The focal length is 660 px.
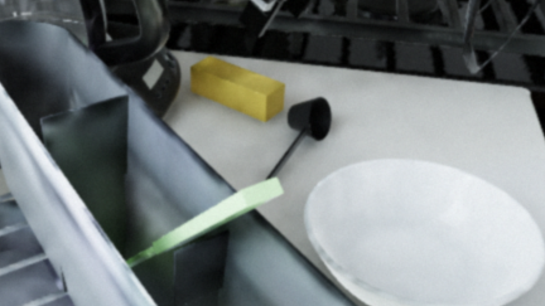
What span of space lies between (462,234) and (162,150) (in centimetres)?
25.3

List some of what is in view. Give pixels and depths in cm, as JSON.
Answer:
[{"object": "yellow block", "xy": [220, 74], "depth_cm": 57.0}, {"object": "white bowl", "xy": [456, 244], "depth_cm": 44.2}, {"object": "black coffee scoop", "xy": [310, 124], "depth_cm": 55.5}, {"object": "pale green bar", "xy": [235, 208], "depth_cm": 18.4}, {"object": "grate", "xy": [293, 24], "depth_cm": 65.4}]

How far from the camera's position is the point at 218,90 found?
0.57 meters

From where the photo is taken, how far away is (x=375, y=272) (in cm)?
41.6

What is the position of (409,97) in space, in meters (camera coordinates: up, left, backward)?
(0.050, -0.122, -0.611)

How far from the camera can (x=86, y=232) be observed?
217 millimetres

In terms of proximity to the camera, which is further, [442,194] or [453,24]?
[453,24]

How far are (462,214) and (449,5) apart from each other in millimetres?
325

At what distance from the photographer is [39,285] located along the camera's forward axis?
0.37 meters

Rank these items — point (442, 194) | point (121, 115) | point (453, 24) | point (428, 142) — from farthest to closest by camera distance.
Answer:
1. point (453, 24)
2. point (428, 142)
3. point (442, 194)
4. point (121, 115)

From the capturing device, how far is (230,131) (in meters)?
0.55

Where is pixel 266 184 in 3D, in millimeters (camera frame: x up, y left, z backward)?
(-9, 2, -182)

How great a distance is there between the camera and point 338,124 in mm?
566

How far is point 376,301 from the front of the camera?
1.202 feet

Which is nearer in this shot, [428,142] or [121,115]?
[121,115]

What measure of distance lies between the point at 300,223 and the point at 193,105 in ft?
0.57

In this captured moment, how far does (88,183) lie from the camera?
0.945 feet

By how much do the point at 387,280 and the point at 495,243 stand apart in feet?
0.24
